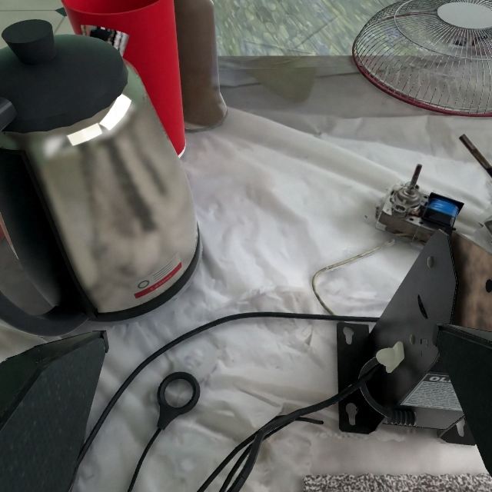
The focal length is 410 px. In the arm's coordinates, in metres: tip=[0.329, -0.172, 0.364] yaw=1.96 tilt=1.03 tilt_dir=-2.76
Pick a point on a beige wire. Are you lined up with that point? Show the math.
Beige wire: pixel (330, 266)
Going straight down, the gripper lands at: (259, 489)
Offset right in the picture ≈ 0.086 m
Offset up in the picture ≈ 0.206 m
Picture right, in the arm's axes = (cos(yaw), sin(yaw)) = (cos(1.96), sin(1.96)) = (-0.379, 0.925)
Picture up, in the arm's axes = (-sin(yaw), cos(yaw)) = (-0.925, -0.379)
Move = offset right × picture right + offset up × picture up = 0.086 × (-0.379, 0.925) + 0.206 × (-0.925, -0.379) = (-0.223, 0.001) m
Target = tip + move = (0.329, -0.172) + (-0.223, 0.001) = (0.106, -0.171) m
Length of the move = √((-0.223)² + 0.001²) = 0.223 m
Lined up (within 0.02 m)? 0.223 ≥ 0.02, so no
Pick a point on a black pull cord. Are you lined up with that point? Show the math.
Black pull cord: pixel (167, 416)
Going straight down, the gripper lands at: (259, 489)
Offset right in the picture ≈ -0.075 m
Offset up in the picture ≈ 0.055 m
Picture right, in the arm's axes = (cos(yaw), sin(yaw)) = (cos(1.96), sin(1.96)) = (-0.379, 0.925)
Picture up, in the arm's axes = (-sin(yaw), cos(yaw)) = (-0.925, -0.379)
Move = offset right × picture right + offset up × picture up = -0.075 × (-0.379, 0.925) + 0.055 × (-0.925, -0.379) = (-0.022, -0.090) m
Target = tip + move = (0.329, -0.172) + (-0.022, -0.090) = (0.307, -0.262) m
Length of the move = √((-0.022)² + (-0.090)²) = 0.093 m
Lined up (within 0.02 m)? 0.093 ≥ 0.02, so no
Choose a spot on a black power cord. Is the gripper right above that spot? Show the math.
Black power cord: pixel (106, 412)
Going straight down, the gripper lands at: (259, 489)
Offset right in the picture ≈ -0.129 m
Offset up in the picture ≈ 0.059 m
Picture right, in the arm's axes = (cos(yaw), sin(yaw)) = (cos(1.96), sin(1.96)) = (-0.379, 0.925)
Picture up, in the arm's axes = (-sin(yaw), cos(yaw)) = (-0.925, -0.379)
Move = offset right × picture right + offset up × picture up = -0.129 × (-0.379, 0.925) + 0.059 × (-0.925, -0.379) = (-0.006, -0.142) m
Target = tip + move = (0.329, -0.172) + (-0.006, -0.142) = (0.323, -0.314) m
Length of the move = √((-0.006)² + (-0.142)²) = 0.142 m
Lined up (within 0.02 m)? 0.142 ≥ 0.02, so no
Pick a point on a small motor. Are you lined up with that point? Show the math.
Small motor: pixel (400, 205)
Going straight down, the gripper lands at: (259, 489)
Offset right in the picture ≈ 0.165 m
Offset up in the picture ≈ 0.263 m
Picture right, in the arm's axes = (cos(yaw), sin(yaw)) = (cos(1.96), sin(1.96)) = (-0.379, 0.925)
Picture up, in the arm's axes = (-sin(yaw), cos(yaw)) = (-0.925, -0.379)
Move = offset right × picture right + offset up × picture up = 0.165 × (-0.379, 0.925) + 0.263 × (-0.925, -0.379) = (-0.306, 0.053) m
Target = tip + move = (0.329, -0.172) + (-0.306, 0.053) = (0.023, -0.119) m
Length of the move = √((-0.306)² + 0.053²) = 0.311 m
Lined up (within 0.02 m)? 0.311 ≥ 0.02, so no
